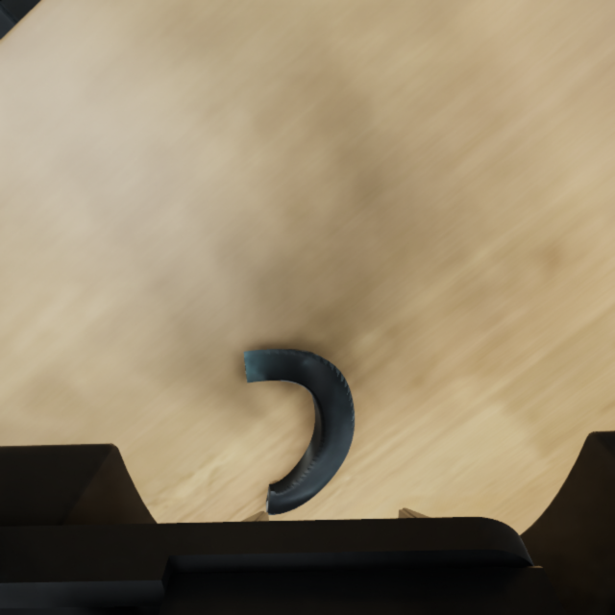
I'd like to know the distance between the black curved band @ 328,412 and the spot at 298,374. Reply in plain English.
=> Roughly 2.2 cm.
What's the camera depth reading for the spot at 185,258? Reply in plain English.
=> 15.6 cm, roughly.
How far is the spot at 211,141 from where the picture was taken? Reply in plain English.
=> Estimated at 14.2 cm.
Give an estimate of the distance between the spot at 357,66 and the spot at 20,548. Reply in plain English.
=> About 14.9 cm.
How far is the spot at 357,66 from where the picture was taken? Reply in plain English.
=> Looks like 14.3 cm.
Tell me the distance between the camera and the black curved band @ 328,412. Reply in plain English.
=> The black curved band @ 328,412 sits about 18.4 cm away.
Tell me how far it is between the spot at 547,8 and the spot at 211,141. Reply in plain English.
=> That's roughly 12.0 cm.
